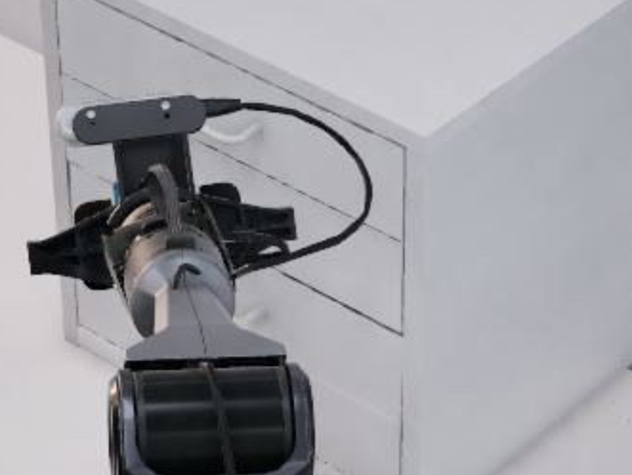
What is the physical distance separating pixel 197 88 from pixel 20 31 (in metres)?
0.617

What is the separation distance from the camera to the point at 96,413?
2.206m

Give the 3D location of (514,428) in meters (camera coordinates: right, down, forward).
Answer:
(0.143, 0.137, 2.139)

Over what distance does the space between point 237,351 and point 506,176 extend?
55.6cm

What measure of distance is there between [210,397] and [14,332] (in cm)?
87.5

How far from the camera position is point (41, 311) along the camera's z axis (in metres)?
2.304

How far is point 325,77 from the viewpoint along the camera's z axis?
194.1 centimetres

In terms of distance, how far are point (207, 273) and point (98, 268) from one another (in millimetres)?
254

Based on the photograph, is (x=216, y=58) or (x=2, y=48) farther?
(x=2, y=48)

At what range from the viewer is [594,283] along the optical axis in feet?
7.043

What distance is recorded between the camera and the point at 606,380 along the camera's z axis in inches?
87.55

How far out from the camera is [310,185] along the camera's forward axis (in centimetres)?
198.7

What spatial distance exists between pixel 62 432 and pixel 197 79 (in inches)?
12.72

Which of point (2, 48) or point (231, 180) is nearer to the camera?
point (231, 180)

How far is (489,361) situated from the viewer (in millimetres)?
2070

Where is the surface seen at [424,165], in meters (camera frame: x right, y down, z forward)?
(0.069, -0.046, 1.899)

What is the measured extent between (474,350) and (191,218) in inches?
16.86

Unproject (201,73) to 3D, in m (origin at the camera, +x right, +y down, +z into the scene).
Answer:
(-0.077, -0.111, 2.009)

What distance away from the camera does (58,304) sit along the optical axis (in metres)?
2.312

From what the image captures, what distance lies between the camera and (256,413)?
1.426 meters

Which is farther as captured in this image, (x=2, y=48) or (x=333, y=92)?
(x=2, y=48)
